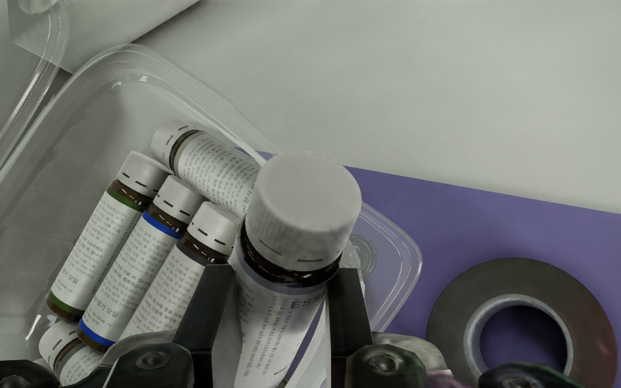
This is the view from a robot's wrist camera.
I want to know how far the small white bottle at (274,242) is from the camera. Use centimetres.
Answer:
about 11 cm
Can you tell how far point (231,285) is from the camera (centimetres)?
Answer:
about 12 cm
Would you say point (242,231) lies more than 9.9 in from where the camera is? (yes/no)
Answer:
no
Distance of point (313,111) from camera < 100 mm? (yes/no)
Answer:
no
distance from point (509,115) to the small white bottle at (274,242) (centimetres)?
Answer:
about 13 cm
